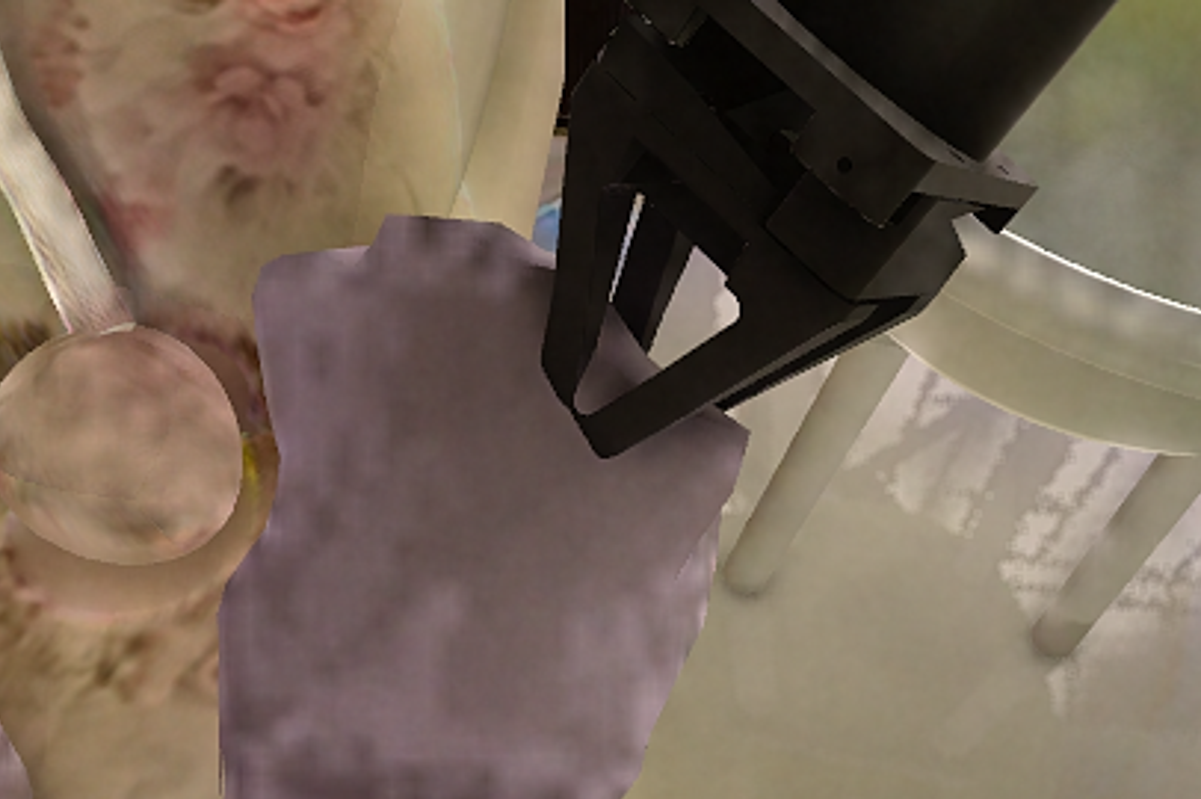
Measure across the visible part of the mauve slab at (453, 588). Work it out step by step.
Real span ≈ 10.5 cm
Endpoints: (239, 565), (703, 616)
Span in the image = √((703 - 239)² + (616 - 565)²) = 467 px
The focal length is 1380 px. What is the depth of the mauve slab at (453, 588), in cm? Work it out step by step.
Distance from the camera = focal length × real span / span in the image = 1380 × 10.5 / 467 = 31.0 cm
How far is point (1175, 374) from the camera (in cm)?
40.6
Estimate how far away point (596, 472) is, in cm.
28.8
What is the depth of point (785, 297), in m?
0.246
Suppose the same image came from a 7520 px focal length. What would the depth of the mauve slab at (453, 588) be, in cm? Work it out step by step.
Distance from the camera = focal length × real span / span in the image = 7520 × 10.5 / 467 = 169.1 cm
